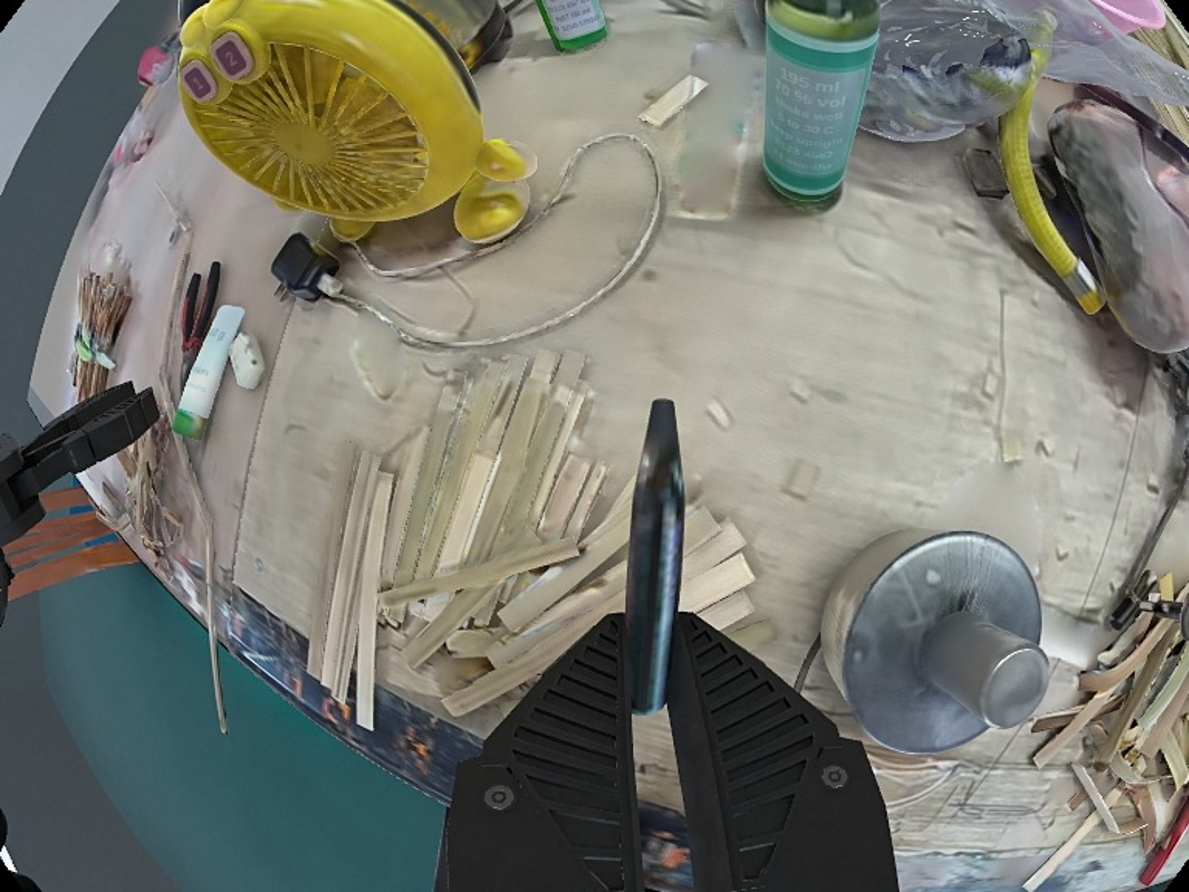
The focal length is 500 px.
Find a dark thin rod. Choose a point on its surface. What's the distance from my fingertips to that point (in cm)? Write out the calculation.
Where the fingertips would meet: at (647, 657), depth ≈ 11.1 cm
Dark thin rod: at (644, 576), depth ≈ 9.5 cm
Forward = object depth - fingertip depth = 9.5 - 11.1 = -1.6 cm
Right of the fingertips ≈ -0.3 cm
Down from the fingertips ≈ -2.5 cm
Total distance = sqrt(forward^2 + right^2 + down^2) = sqrt((-1.6)^2 + (-0.3)^2 + (-2.5)^2) = 3.0 cm
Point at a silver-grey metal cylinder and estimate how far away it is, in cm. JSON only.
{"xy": [855, 627], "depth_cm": 17.2}
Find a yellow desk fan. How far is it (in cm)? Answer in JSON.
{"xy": [313, 61], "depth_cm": 17.1}
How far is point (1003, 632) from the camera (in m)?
0.123
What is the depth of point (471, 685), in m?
0.260
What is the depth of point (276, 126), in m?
0.195
